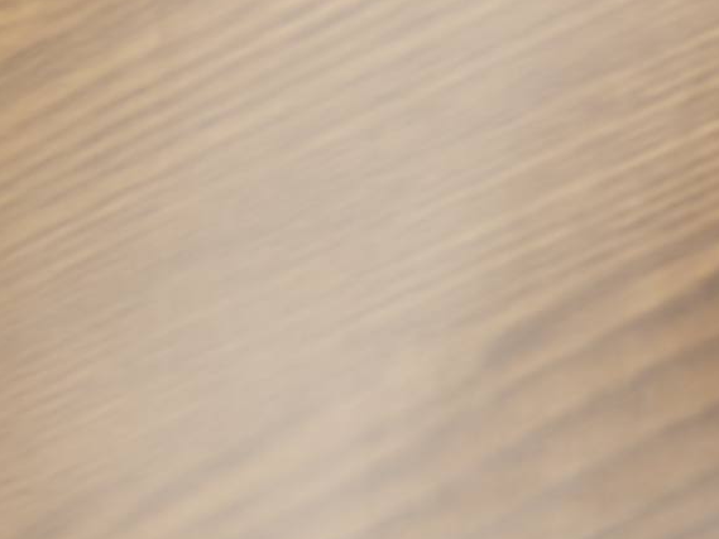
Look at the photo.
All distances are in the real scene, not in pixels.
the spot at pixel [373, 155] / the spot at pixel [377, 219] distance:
1.3 cm.
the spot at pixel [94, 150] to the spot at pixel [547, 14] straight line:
9.6 cm.
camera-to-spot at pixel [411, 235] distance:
22.7 cm.
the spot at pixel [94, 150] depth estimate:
23.8 cm.
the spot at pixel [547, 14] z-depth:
21.7 cm.
